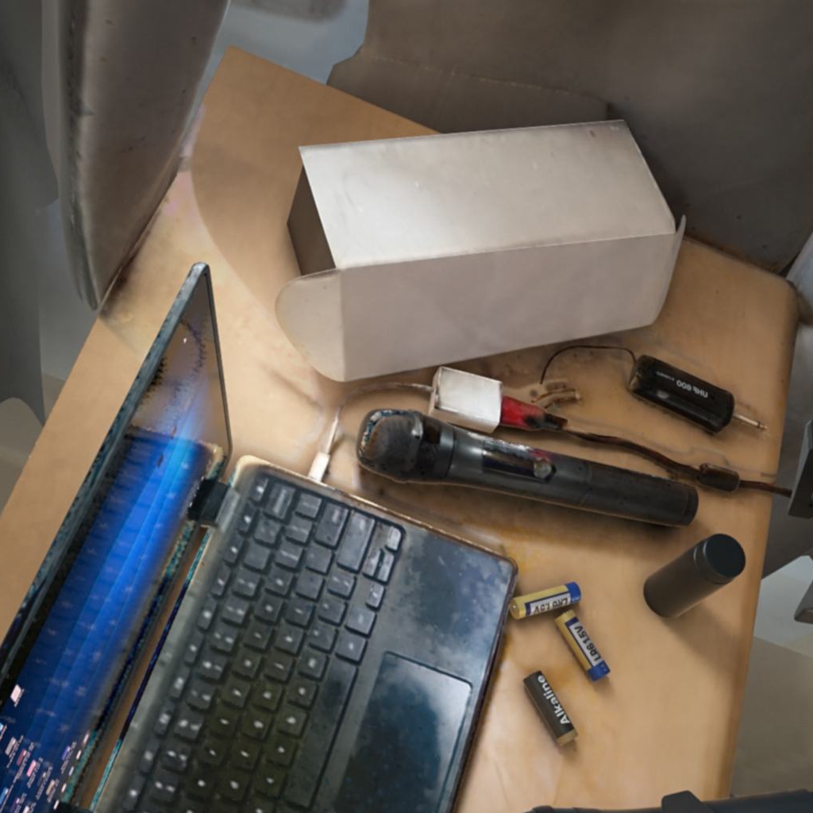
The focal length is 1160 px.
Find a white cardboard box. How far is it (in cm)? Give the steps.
Position in the image: (461, 278)
Edges: (298, 266), (683, 233)
Size in pixels = √((683 - 298)² + (266 - 233)²) = 386 px
Actual size ≈ 28.0 cm
Distance from the camera = focal length × actual size / size in pixels = 1160 × 28.0 / 386 = 84.1 cm
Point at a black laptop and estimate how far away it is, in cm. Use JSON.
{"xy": [218, 767], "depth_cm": 69.3}
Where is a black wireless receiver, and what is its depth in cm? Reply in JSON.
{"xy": [669, 389], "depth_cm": 87.9}
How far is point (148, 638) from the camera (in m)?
0.706
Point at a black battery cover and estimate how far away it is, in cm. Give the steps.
Position in the image: (687, 586)
Edges: (680, 554), (708, 597)
Size in pixels = √((708 - 680)² + (597 - 554)²) = 51 px
Actual size ≈ 3.4 cm
Distance from the camera = focal length × actual size / size in pixels = 1160 × 3.4 / 51 = 77.3 cm
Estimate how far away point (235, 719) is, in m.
0.706
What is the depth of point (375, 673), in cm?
74.2
